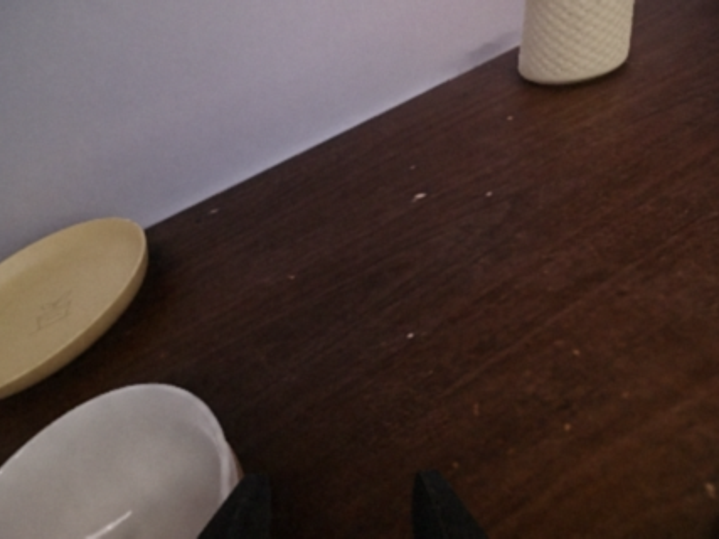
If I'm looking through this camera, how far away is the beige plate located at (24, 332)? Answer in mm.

331 millimeters

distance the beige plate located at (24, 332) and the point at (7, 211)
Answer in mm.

144 millimeters

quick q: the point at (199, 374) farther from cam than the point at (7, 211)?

no

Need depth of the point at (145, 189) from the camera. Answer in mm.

439 millimeters

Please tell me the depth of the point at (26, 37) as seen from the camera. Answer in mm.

331 millimeters

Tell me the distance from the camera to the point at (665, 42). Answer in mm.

417 millimeters

